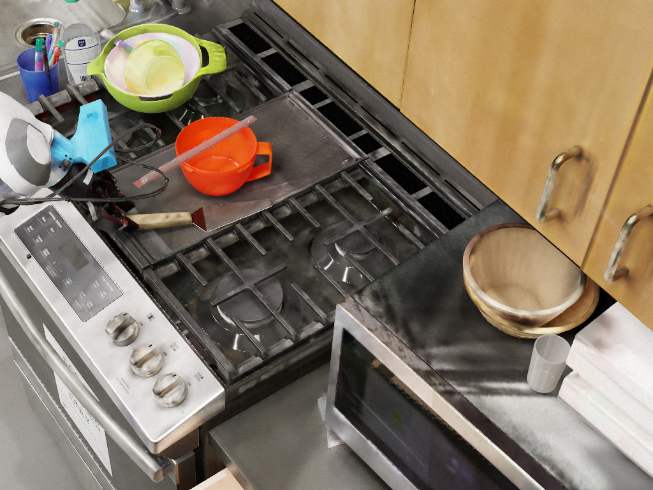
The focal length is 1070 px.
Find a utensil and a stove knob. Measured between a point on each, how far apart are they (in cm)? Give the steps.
Utensil: pixel (211, 215), depth ~ 182.4 cm
Stove knob: pixel (168, 395), depth ~ 159.8 cm
Offset across the image ~ 28.0 cm
Depth offset = 182.4 - 159.8 = 22.6 cm
Distance = sqrt(offset across the image**2 + depth offset**2) = sqrt(28.0**2 + 22.6**2) = 36.0 cm
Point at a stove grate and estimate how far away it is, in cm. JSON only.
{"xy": [69, 90], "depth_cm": 202.7}
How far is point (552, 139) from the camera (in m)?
1.194
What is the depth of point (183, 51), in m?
2.012
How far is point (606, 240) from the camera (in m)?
1.189
